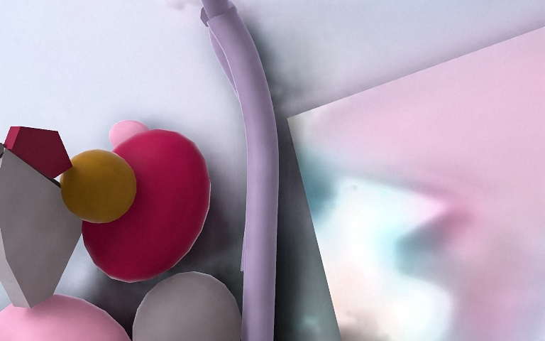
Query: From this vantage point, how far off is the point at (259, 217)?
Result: roughly 28.5 cm
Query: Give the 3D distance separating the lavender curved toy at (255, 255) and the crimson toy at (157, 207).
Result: roughly 3.3 cm
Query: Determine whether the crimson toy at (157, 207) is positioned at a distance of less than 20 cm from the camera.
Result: no
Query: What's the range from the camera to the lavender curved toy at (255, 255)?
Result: roughly 28.3 cm
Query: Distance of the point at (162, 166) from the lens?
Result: roughly 28.6 cm
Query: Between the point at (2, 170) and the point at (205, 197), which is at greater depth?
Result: the point at (205, 197)
